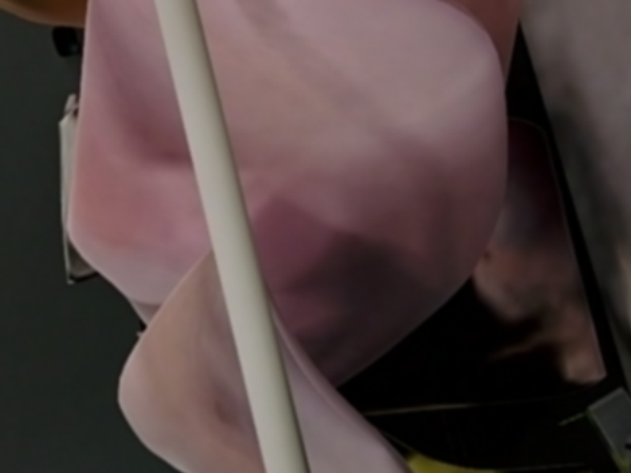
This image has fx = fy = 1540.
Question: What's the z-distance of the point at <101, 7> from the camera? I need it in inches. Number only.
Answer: 33.1

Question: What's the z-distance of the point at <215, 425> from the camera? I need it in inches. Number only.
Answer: 41.2

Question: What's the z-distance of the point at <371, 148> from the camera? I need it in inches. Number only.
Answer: 38.1

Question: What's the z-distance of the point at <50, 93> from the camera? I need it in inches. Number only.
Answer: 91.0

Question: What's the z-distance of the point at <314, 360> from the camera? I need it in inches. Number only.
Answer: 58.7

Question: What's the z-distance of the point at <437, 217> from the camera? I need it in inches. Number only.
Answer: 44.5

